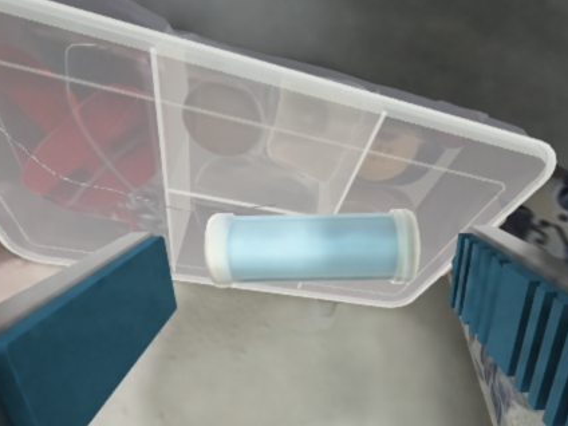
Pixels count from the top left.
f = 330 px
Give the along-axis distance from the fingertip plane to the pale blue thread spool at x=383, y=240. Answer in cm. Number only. 0.7
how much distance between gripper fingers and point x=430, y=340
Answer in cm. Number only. 9.9
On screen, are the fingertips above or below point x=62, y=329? above
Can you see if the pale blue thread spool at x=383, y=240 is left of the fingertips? no
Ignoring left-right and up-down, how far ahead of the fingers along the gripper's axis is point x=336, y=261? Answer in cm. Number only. 0.6
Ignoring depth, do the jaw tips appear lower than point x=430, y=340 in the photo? no
